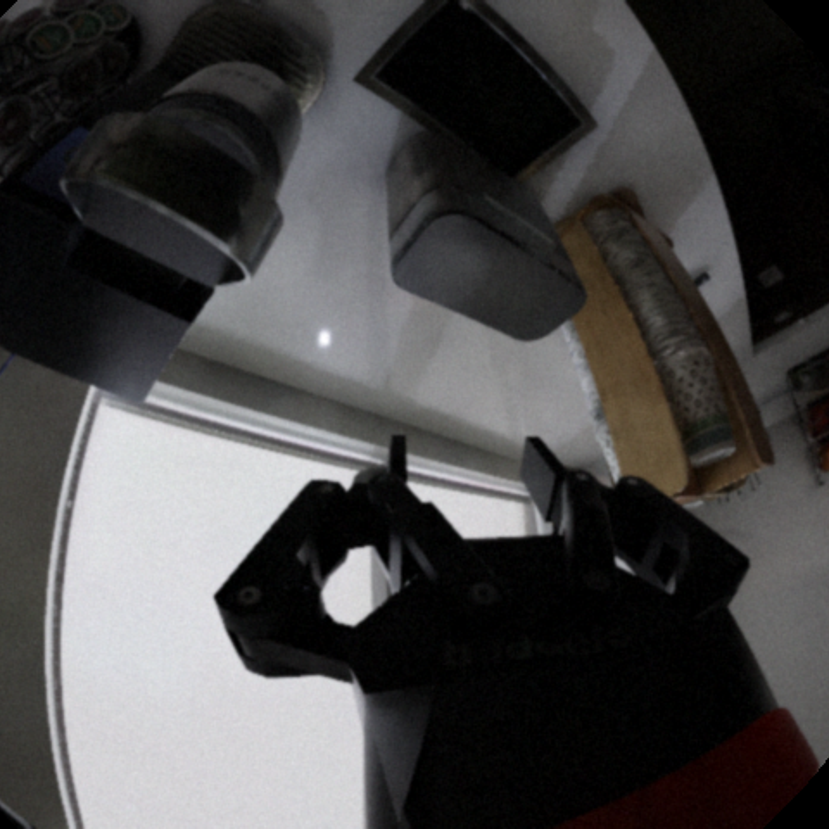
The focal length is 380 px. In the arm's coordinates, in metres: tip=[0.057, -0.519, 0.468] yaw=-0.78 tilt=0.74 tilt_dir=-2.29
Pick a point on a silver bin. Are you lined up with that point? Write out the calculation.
Silver bin: pixel (461, 259)
Where the gripper would land if lowered straight down: (402, 107)
Offset right in the image ~ 0.050 m
Offset up in the image ~ -0.094 m
Image right, in the arm's axes = (cos(yaw), sin(yaw)) = (cos(-0.78), sin(-0.78)) = (0.711, -0.703)
Image up, in the arm's axes = (-sin(yaw), cos(yaw)) = (0.703, 0.711)
Move = offset right * image right + offset up * image up = 0.050 * (0.711, -0.703) + (-0.094) * (0.703, 0.711) = (-0.031, -0.102) m
New position = tip + move = (0.057, -0.519) + (-0.031, -0.102) = (0.026, -0.621) m
Distance to move = sqrt((-0.031)**2 + (-0.102)**2) = 0.107 m
Lined up (within 0.02 m)? 0.107 >= 0.02, so no
